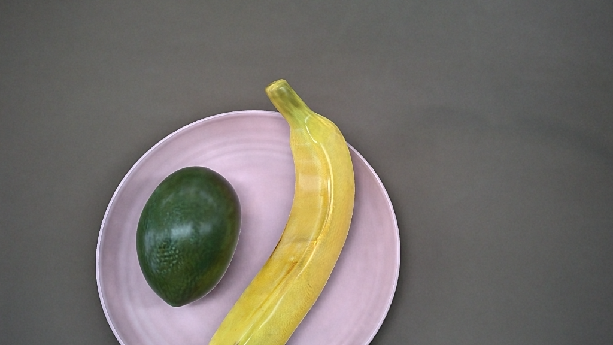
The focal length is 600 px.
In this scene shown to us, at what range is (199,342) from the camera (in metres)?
0.393

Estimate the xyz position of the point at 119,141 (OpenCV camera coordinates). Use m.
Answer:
(-0.142, -0.023, 0.453)

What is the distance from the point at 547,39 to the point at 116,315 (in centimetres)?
38.5

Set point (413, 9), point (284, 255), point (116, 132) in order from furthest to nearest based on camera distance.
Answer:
point (413, 9) > point (116, 132) > point (284, 255)

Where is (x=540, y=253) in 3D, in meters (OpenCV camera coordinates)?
(0.162, 0.056, 0.413)

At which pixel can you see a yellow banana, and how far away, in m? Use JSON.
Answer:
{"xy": [325, 193], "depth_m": 0.385}

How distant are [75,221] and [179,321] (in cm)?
10.9

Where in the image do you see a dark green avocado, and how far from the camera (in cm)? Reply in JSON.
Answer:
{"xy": [194, 262], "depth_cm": 35.6}

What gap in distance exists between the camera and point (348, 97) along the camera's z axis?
0.464 meters

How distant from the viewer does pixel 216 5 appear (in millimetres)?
500

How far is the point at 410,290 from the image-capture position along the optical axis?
1.330 ft

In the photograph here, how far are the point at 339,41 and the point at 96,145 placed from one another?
0.207 meters

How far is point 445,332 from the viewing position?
0.394m

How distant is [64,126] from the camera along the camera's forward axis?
459 millimetres

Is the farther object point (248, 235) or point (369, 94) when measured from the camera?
point (369, 94)

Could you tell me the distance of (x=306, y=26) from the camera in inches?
19.28

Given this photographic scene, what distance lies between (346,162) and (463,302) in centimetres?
12.3

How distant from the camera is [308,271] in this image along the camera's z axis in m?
0.373

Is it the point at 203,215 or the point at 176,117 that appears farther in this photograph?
the point at 176,117
